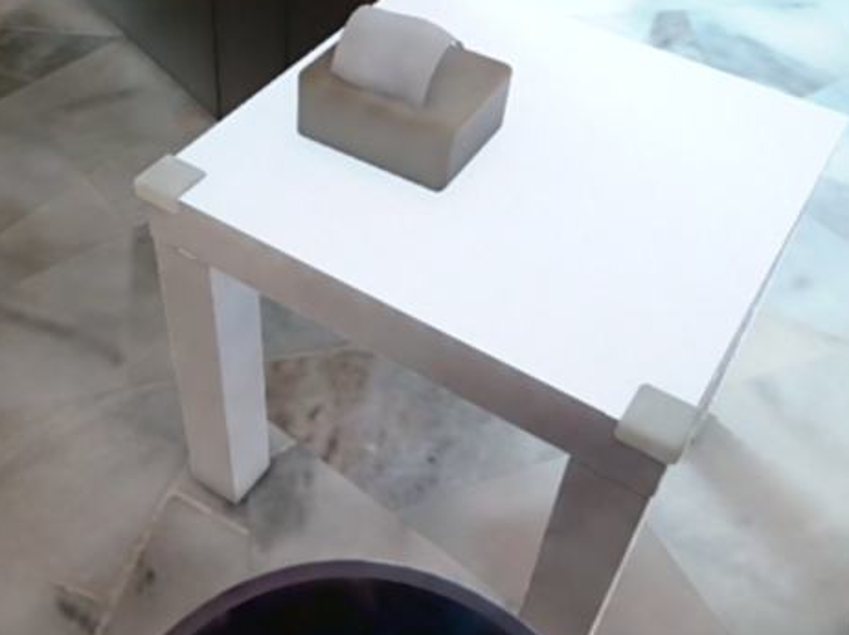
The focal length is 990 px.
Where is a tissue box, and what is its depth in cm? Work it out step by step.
Location: (419, 85)
Endpoints: (316, 58), (495, 133)
Span in pixels = sqrt((495 - 316)**2 + (133 - 58)**2) = 194 px
True span ~ 12.5 cm
Distance = focal length * true span / span in pixels = 990 * 12.5 / 194 = 63.8 cm
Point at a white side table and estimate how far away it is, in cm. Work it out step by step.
Location: (677, 195)
Endpoints: (196, 140), (716, 395)
Span in pixels = sqrt((716 - 196)**2 + (395 - 140)**2) = 579 px
True span ~ 34.7 cm
Distance = focal length * true span / span in pixels = 990 * 34.7 / 579 = 59.3 cm
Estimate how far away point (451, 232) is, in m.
0.59
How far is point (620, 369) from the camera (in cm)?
52.3
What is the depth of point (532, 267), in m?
0.57
